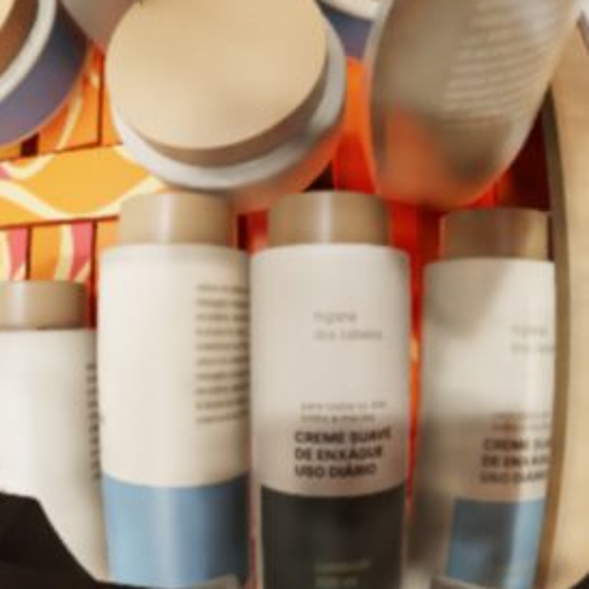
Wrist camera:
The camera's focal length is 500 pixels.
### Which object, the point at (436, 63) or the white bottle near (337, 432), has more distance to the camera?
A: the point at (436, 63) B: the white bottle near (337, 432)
B

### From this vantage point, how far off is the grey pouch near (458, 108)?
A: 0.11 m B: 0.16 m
A

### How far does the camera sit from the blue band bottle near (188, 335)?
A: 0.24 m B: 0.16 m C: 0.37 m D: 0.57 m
B

